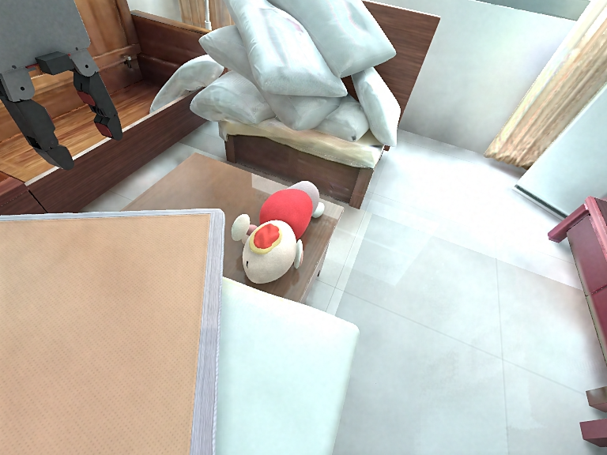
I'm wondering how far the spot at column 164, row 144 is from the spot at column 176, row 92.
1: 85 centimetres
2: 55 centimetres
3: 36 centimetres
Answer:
3
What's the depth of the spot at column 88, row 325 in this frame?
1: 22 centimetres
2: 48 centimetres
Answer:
2
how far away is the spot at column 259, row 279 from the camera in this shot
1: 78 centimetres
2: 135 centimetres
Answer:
1
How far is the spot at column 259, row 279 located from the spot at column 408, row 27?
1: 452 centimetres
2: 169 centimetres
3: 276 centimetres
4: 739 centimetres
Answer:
2
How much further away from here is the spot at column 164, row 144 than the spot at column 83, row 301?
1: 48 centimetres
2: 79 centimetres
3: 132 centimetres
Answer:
3
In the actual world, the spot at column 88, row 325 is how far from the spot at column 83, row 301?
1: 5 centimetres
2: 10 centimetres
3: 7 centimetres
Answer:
1
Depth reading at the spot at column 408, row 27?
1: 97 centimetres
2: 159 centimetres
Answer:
2
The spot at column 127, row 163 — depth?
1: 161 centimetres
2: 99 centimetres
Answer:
1
